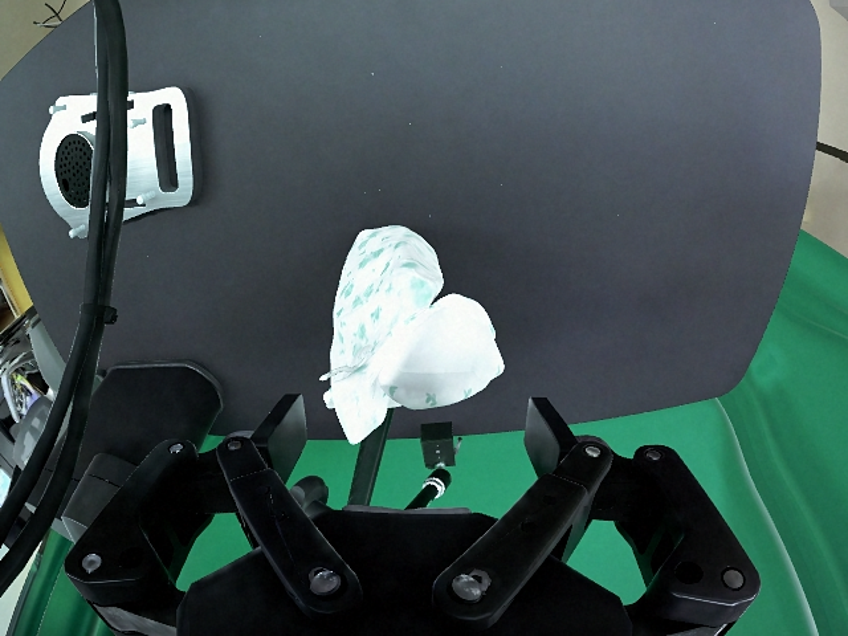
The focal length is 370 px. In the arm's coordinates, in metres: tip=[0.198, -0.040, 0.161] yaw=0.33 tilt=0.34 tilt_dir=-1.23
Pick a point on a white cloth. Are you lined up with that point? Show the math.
White cloth: pixel (404, 333)
Going straight down, the gripper lands at: (417, 306)
Gap right in the picture: about -0.007 m
Gap up in the picture: about -0.009 m
Picture right, in the arm's axes = (cos(yaw), sin(yaw)) = (cos(0.33), sin(0.33)) = (0.946, 0.324)
Picture up, in the arm's axes = (-sin(yaw), cos(yaw)) = (-0.324, 0.946)
Move = gap right * picture right + gap up * picture up = -0.007 * (0.946, 0.324) + (-0.009) * (-0.324, 0.946) = (-0.004, -0.011) m
New position = tip + move = (0.198, -0.040) + (-0.004, -0.011) = (0.194, -0.051) m
Length of the move = sqrt((-0.004)^2 + (-0.011)^2) = 0.012 m
Lined up (within 0.02 m)? 0.012 < 0.02, so yes
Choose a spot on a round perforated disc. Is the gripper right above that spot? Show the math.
Round perforated disc: pixel (72, 186)
Going straight down, the gripper lands at: (417, 306)
Gap right in the picture: about -0.390 m
Gap up in the picture: about 0.092 m
Picture right, in the arm's axes = (cos(yaw), sin(yaw)) = (cos(0.33), sin(0.33)) = (0.946, 0.324)
Picture up, in the arm's axes = (-sin(yaw), cos(yaw)) = (-0.324, 0.946)
Move = gap right * picture right + gap up * picture up = -0.390 * (0.946, 0.324) + 0.092 * (-0.324, 0.946) = (-0.399, -0.039) m
New position = tip + move = (0.198, -0.040) + (-0.399, -0.039) = (-0.201, -0.079) m
Length of the move = sqrt((-0.399)^2 + (-0.039)^2) = 0.401 m
Lined up (within 0.02 m)? 0.401 >= 0.02, so no
